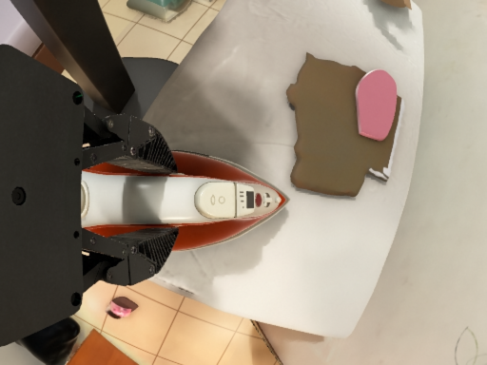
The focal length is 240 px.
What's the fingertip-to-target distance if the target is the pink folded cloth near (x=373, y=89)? about 38.8 centimeters
